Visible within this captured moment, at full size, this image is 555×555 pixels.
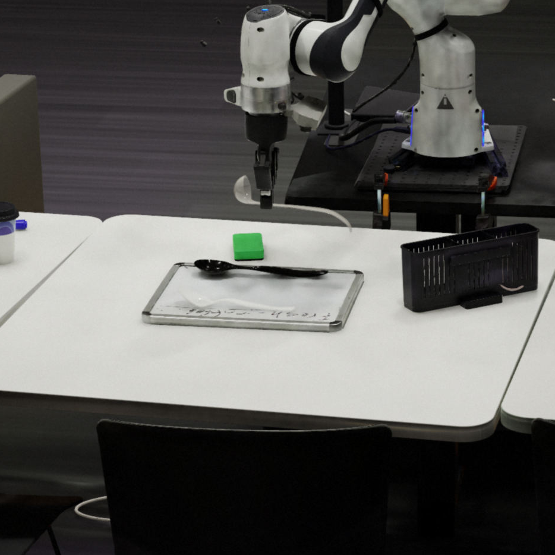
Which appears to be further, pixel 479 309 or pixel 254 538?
pixel 479 309

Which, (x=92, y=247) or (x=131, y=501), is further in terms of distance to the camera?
(x=92, y=247)

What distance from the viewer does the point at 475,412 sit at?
3831 millimetres

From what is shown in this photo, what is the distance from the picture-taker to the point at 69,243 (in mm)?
4656

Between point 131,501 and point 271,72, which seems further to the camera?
point 271,72

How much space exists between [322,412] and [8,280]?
0.866 m

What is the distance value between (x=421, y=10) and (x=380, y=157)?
1.168 ft

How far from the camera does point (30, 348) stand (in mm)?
4137

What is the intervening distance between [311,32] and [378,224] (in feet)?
2.099

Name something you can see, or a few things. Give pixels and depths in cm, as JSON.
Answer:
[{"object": "black spoon", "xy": [221, 266], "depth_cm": 444.8}, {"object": "black utensil holder", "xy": [460, 264], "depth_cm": 425.7}, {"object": "clear spoon", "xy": [241, 196], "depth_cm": 426.8}, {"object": "green board eraser", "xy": [254, 248], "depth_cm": 454.1}]

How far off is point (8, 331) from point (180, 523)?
2.263 feet

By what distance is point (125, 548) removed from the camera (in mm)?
3745

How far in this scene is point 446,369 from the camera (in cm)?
400.5

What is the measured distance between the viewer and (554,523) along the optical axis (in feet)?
12.069

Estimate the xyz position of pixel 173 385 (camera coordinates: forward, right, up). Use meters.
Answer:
(3.967, -0.171, -0.178)

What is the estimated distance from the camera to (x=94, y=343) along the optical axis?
415.4 cm

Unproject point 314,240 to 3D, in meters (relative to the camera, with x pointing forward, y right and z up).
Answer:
(4.634, 0.072, 0.072)

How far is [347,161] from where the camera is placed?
16.363 feet
